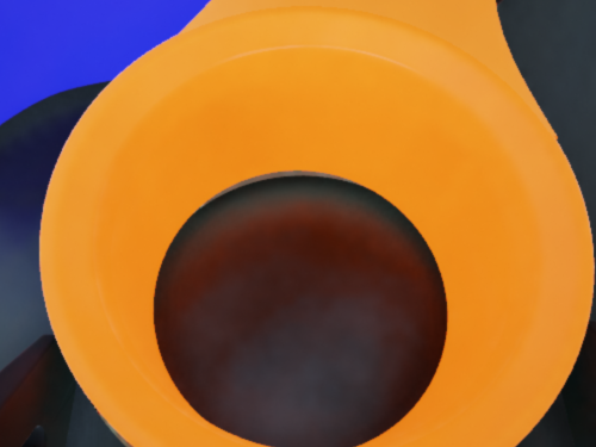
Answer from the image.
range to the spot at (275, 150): 13.4 centimetres
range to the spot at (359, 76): 11.1 centimetres
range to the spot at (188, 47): 10.1 centimetres
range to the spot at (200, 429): 7.8 centimetres
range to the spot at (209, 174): 13.0 centimetres
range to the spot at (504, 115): 9.9 centimetres
